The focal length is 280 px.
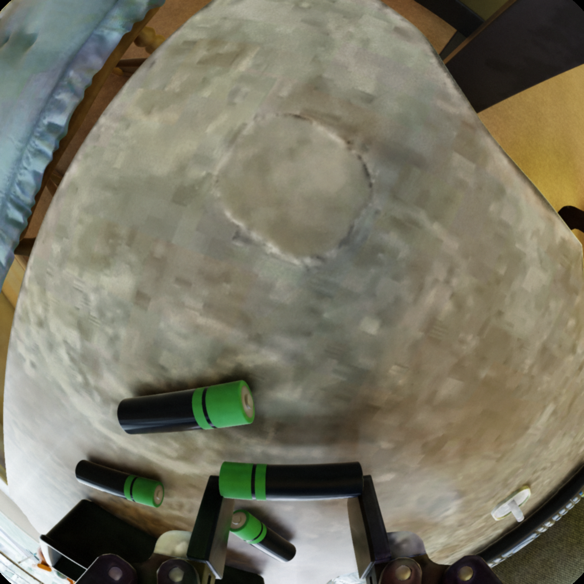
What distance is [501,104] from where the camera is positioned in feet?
1.739

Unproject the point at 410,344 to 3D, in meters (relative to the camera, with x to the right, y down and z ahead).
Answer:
(0.039, 0.017, 0.086)

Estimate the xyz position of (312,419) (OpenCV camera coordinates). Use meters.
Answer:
(0.007, 0.046, 0.093)

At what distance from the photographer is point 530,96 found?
0.510 metres

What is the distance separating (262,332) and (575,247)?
5.40 inches

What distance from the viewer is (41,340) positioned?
8.6cm

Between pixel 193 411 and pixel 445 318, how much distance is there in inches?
3.40

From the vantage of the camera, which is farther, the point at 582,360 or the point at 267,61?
the point at 582,360

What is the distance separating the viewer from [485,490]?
11.3cm

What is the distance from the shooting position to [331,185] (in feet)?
0.241

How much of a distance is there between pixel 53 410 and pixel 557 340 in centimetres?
25.0

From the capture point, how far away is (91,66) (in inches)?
5.97

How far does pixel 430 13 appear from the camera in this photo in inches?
18.08

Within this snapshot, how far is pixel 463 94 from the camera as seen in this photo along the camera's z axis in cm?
6.4

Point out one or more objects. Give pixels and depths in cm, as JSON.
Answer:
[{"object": "battery", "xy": [245, 486], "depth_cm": 7.7}]

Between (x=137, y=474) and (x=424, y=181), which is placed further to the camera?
(x=137, y=474)

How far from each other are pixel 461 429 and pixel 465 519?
11.4 cm

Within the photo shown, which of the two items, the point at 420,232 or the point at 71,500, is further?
the point at 71,500
